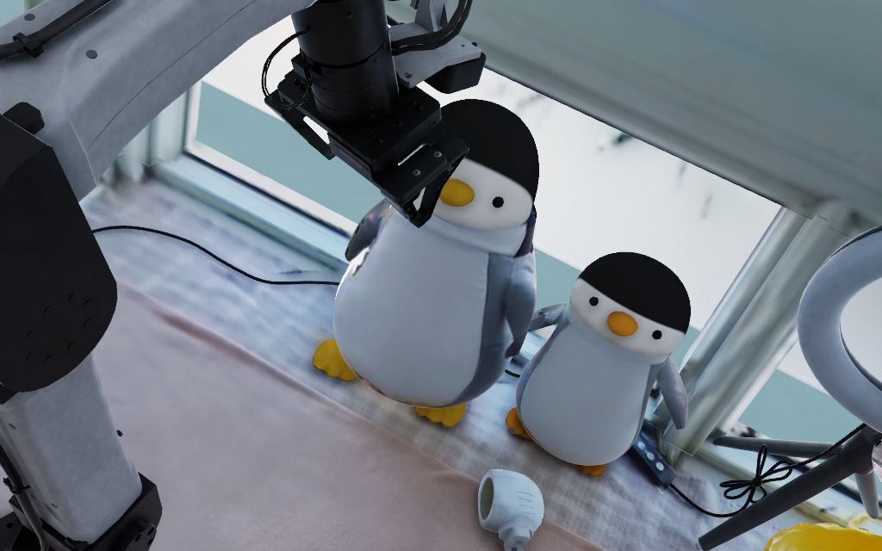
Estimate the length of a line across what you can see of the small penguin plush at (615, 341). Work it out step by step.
Actual size ~ 23.9 cm
Opposite edges: (583, 472), (638, 253)
Apparent size = sqrt((638 - 583)**2 + (472 - 253)**2) = 226 px
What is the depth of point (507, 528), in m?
0.758
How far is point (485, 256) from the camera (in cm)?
78.1
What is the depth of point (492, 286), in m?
0.798
